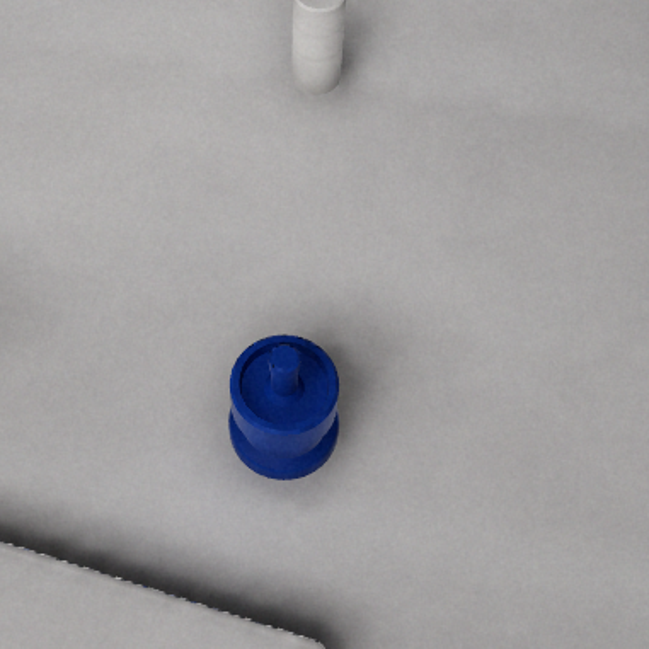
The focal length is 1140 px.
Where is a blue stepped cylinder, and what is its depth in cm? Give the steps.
Location: (269, 396)
Opposite edges: (283, 334), (283, 480)
Apparent span = 480 - 334 = 146 px
Actual span: about 1.9 cm
Distance = focal length * actual span / apparent span = 1140 * 1.9 / 146 = 14.8 cm
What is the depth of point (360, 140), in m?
0.172
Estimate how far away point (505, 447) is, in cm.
14.6
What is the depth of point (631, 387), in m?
0.150
